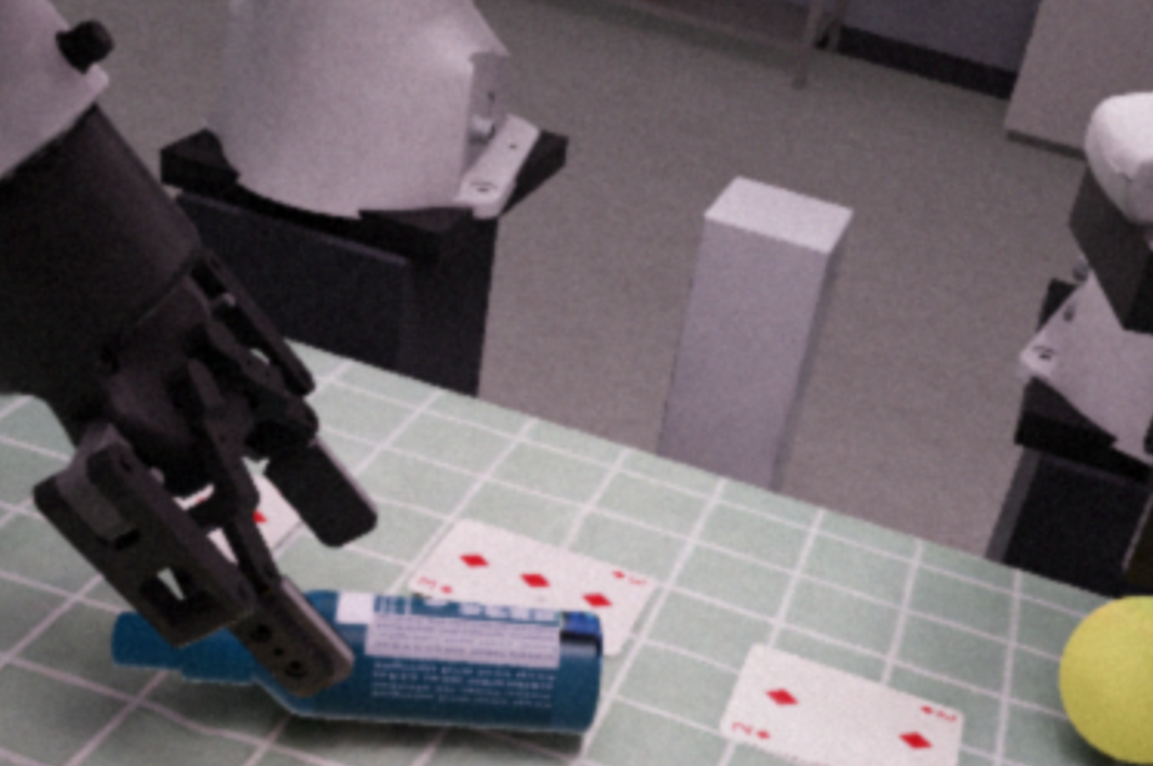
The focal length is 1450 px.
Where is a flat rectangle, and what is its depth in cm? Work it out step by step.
Position in the image: (814, 721)
Opposite edges: (736, 687), (957, 761)
Size in the image = √((957 - 736)² + (761 - 687)²) = 233 px
Actual size ≈ 8.6 cm
Depth = focal length × actual size / size in the image = 1450 × 8.6 / 233 = 53.5 cm
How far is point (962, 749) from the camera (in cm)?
54.4
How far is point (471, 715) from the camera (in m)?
0.478
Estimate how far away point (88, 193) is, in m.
0.371
